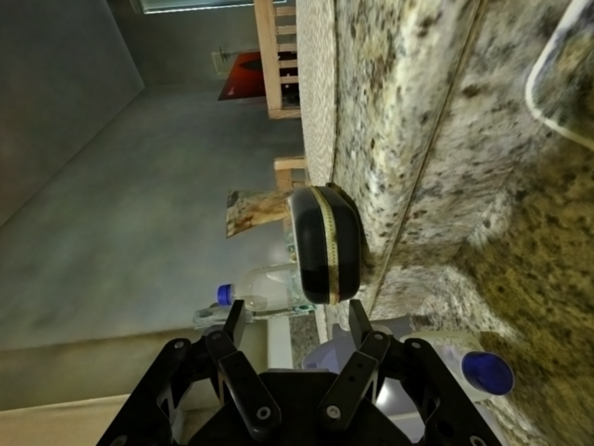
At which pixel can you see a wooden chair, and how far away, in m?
[264,38], 0.767 m

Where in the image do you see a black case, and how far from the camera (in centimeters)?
(312,215), 21.2 centimeters

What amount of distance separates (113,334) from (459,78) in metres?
1.332

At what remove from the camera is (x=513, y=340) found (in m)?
0.209

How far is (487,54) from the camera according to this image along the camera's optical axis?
0.434 ft

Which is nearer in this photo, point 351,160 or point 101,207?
point 351,160

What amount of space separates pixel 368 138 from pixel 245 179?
1.632 meters

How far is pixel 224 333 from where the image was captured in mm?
139

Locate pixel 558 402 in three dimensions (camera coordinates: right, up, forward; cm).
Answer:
(19.0, -13.0, 17.7)

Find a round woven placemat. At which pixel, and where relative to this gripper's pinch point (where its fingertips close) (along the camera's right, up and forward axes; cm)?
[325, 80], offset (3.1, 22.3, 8.0)

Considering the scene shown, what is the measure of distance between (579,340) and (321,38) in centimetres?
34.0

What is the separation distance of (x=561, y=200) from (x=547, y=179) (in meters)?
0.016

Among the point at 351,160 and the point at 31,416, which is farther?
the point at 31,416

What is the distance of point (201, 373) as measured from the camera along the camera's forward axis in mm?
132

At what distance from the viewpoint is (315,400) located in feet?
0.334

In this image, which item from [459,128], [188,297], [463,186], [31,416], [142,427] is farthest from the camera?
[188,297]

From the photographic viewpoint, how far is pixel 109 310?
3.553 ft

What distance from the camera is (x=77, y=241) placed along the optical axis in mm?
1397

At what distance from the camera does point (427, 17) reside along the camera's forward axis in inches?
4.34

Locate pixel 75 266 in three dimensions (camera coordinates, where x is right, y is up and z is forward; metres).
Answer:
(-1.151, -0.228, 1.268)
